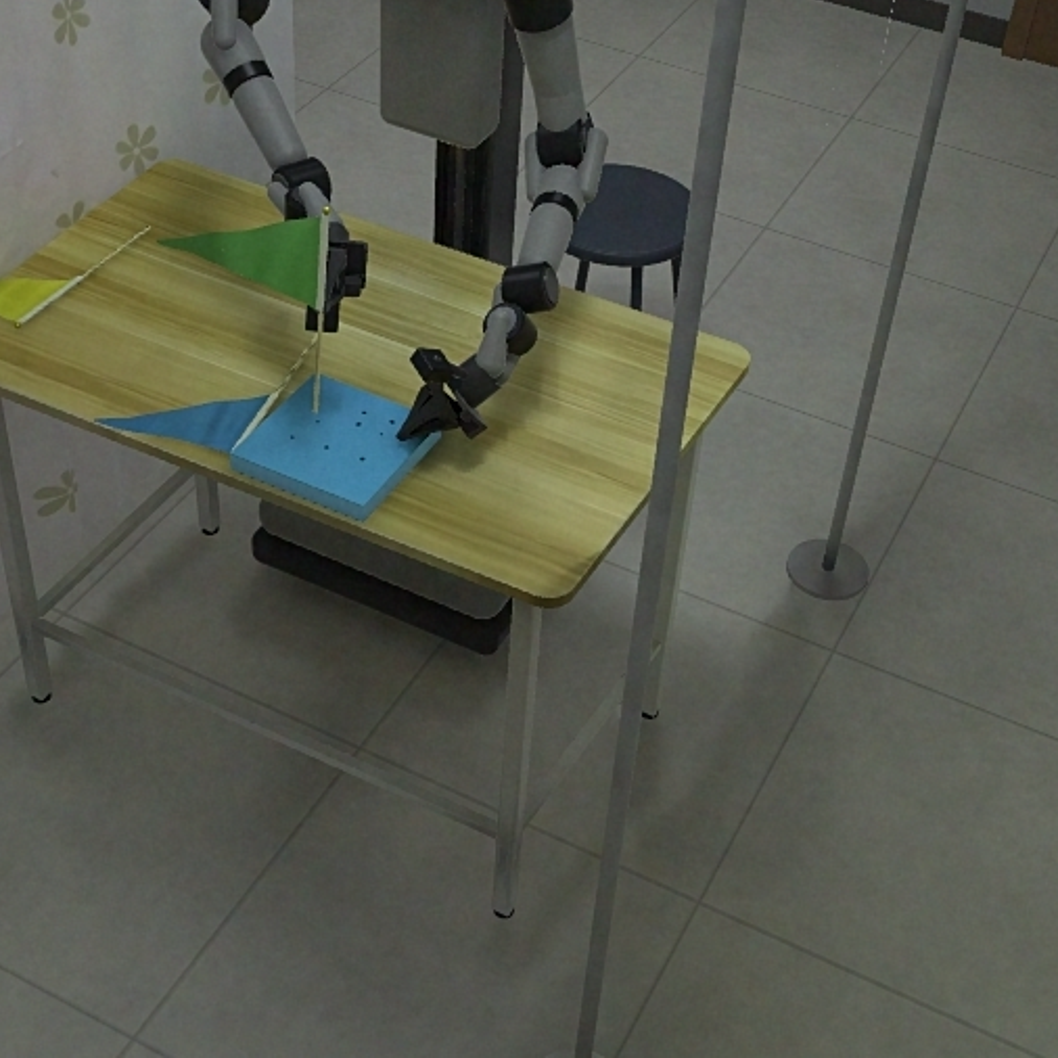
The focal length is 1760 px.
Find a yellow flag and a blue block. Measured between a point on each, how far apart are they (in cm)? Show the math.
Yellow flag: pixel (11, 304), depth: about 249.2 cm
Blue block: pixel (362, 444), depth: about 226.6 cm
Offset across the image: about 55.4 cm
Depth offset = 249.2 - 226.6 = 22.6 cm
Straight-line distance = sqrt(offset across the image^2 + depth offset^2) = sqrt(55.4^2 + 22.6^2) = 59.8 cm
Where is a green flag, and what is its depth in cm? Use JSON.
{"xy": [297, 272], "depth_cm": 206.7}
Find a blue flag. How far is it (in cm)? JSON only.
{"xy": [205, 429], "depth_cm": 230.9}
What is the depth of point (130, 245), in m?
2.624
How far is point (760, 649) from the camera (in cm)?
308.6
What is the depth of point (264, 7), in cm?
234.8
